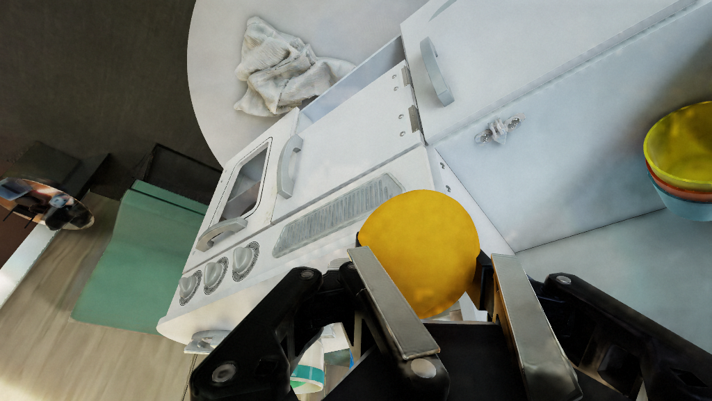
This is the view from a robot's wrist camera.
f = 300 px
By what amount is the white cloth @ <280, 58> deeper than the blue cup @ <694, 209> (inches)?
10.8
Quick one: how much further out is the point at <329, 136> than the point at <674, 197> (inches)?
6.8
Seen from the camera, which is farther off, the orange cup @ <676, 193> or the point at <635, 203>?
point at <635, 203>
